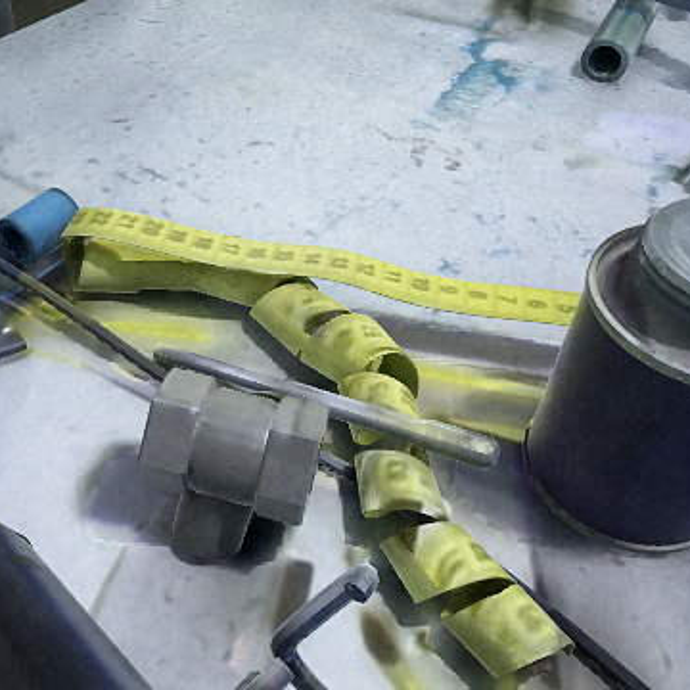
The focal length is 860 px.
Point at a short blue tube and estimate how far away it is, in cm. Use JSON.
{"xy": [29, 230], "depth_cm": 33.6}
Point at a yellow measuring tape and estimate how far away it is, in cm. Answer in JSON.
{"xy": [317, 334], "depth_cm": 29.6}
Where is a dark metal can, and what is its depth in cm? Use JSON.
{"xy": [662, 451], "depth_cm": 23.0}
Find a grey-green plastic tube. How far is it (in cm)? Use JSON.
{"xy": [631, 29], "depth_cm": 45.7}
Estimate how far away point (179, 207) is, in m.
0.38
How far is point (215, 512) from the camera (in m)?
0.25
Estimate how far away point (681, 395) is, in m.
0.21
